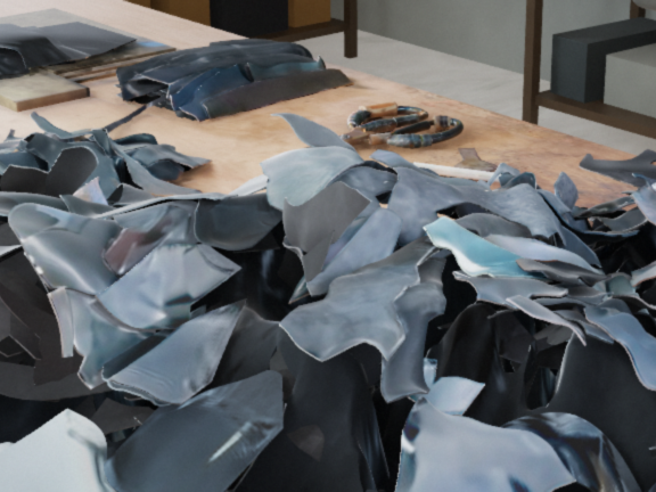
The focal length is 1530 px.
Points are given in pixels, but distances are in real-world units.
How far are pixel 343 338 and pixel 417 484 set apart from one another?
113mm

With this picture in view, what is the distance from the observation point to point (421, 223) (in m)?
1.096

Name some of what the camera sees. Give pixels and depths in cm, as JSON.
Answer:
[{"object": "scissors", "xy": [360, 137], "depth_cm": 158.3}, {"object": "rectangular block", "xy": [30, 87], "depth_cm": 178.2}]

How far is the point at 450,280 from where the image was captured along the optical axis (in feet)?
3.619

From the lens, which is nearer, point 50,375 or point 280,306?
point 50,375

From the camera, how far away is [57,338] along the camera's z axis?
96.2 cm

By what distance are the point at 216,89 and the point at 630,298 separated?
0.811 metres

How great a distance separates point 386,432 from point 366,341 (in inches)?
3.76

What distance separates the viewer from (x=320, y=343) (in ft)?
3.073

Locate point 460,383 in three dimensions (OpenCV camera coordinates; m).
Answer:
(0.082, 0.085, 0.950)

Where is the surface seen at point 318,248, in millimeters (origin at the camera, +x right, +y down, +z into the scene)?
(-6, 2, 1007)

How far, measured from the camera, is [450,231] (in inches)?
41.76

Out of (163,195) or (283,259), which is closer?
(283,259)

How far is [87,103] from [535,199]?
2.505 feet

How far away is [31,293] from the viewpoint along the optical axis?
3.225 ft

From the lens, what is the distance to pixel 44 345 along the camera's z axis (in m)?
0.956

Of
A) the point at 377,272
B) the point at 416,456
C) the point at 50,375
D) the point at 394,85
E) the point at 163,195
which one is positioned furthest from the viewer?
the point at 394,85

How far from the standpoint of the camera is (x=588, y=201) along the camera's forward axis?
1.430 m
